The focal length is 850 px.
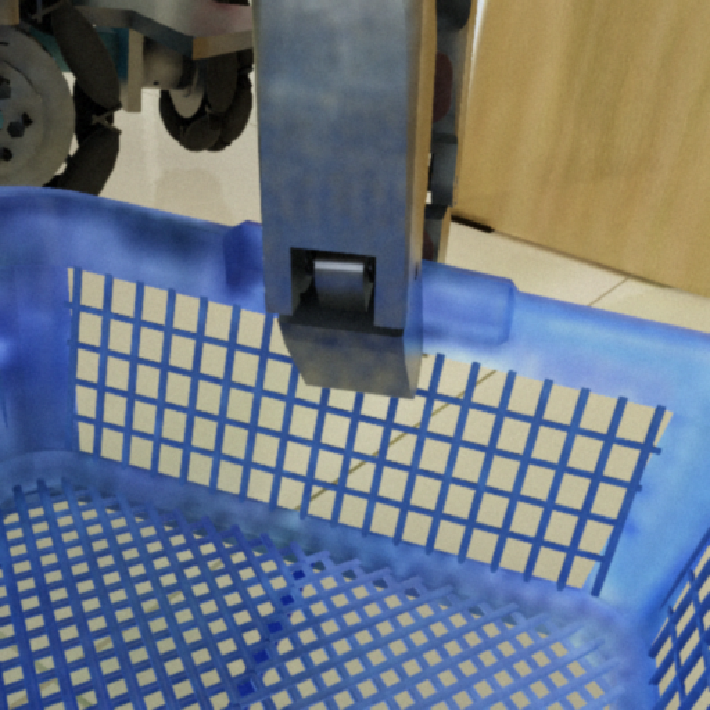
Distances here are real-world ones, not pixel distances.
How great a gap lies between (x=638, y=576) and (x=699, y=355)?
0.235ft

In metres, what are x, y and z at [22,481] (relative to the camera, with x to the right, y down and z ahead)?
(-0.114, 0.044, 0.293)

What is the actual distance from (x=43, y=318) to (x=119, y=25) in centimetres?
26.4

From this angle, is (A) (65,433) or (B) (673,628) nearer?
(B) (673,628)

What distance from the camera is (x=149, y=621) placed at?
0.813 feet

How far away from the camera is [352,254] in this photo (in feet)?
0.678

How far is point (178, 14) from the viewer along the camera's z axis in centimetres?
49.9

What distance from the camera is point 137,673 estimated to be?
231 mm

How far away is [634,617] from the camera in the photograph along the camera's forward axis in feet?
0.871

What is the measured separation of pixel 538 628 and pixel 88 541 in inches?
5.76

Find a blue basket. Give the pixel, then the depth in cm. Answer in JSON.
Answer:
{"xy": [669, 361], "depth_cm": 25.1}

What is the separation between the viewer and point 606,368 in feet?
0.839

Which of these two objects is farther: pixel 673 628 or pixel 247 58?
pixel 247 58

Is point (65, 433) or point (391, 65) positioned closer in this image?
point (391, 65)

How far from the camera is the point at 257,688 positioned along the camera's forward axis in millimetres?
231

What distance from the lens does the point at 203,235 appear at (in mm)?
273

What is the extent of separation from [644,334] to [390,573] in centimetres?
11.0

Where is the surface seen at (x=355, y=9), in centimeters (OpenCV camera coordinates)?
(0.0, -6.8, 16.9)
